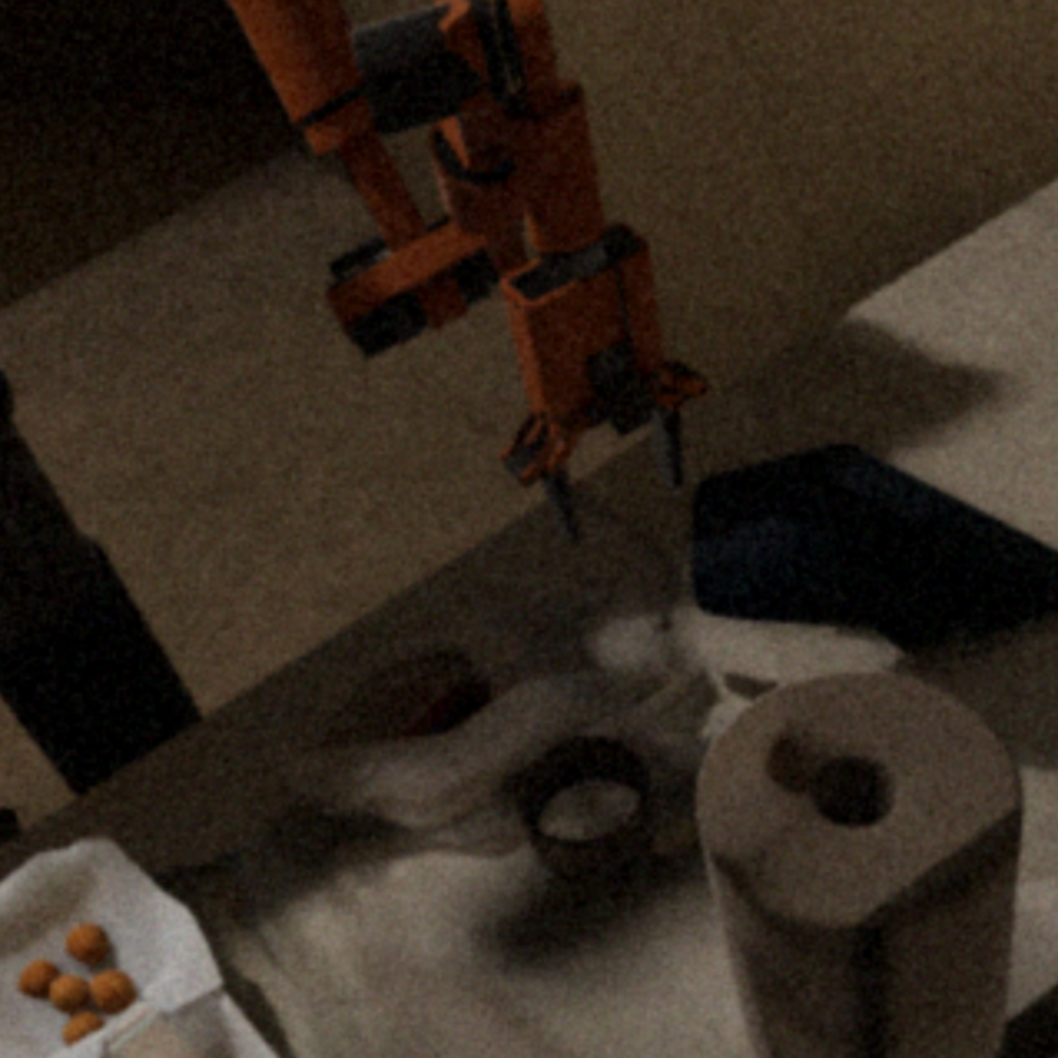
[request] how wide the tape roll at <625, 771> is? Reply in plain English.
[reply] About 8.5 centimetres across.
[request] Straight-line distance, the large white paper roll at <824, 834> to the dark blue slab at <830, 535>? Reply in plain English.
[reply] roughly 44.4 centimetres
[request] What's the distance to the dark blue slab from the camera position? Reply in plain English.
[reply] Depth: 105.5 centimetres.
[request] Which sits in front relative to the camera, the tape roll at <625, 771> or the large white paper roll at <824, 834>? Reply in plain English.
[reply] The closer one is the large white paper roll.
